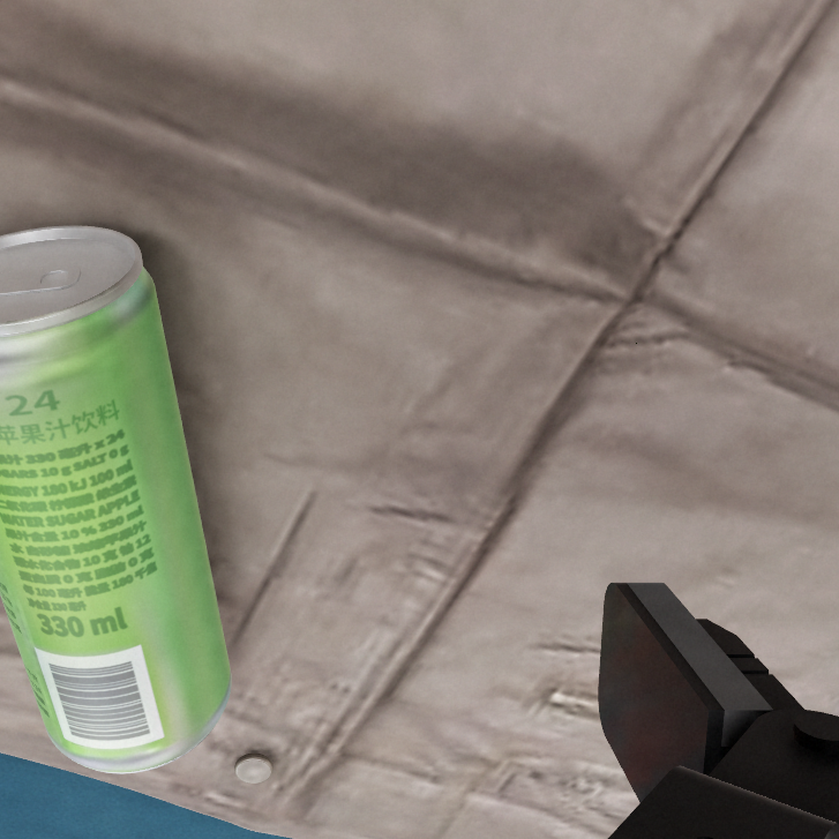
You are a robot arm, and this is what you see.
### Compute the up-down displacement of the green drink can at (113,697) from the gripper's pointing axis in the gripper frame.
down by 7.3 cm

### is it lined up with the point at (442,124) within 4 cm or not
(Y/N)
N

### Where is the green drink can left-right relative to the gripper fingers, and how far?
left by 4.9 cm

### What's the approach-axis offset to the green drink can from the fingertips?
11.7 cm

### Would a 9 cm advance of the TCP along its approach vector fall short of the point at (764,301)? (Y/N)
Y

### Along the gripper's pointing direction, how far is the fingertip plane from the point at (748,214)?
13.8 cm

### To aim the TCP right at the point at (764,301), is that up or down in the image?
up

